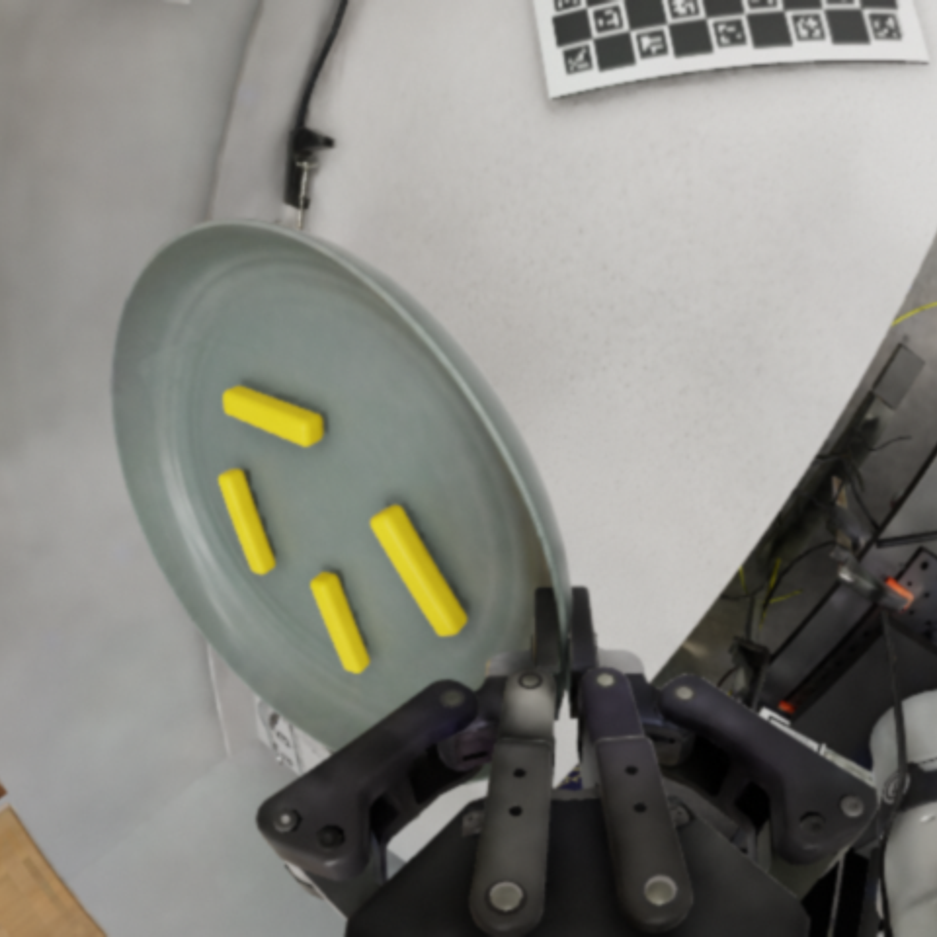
[request] In the gripper's camera frame: up or down to point at the yellow stick at (278, 416)?
[reply] Up
[request] The yellow stick at (278, 416) — left of the gripper or not? Reply YES or NO.
[reply] YES
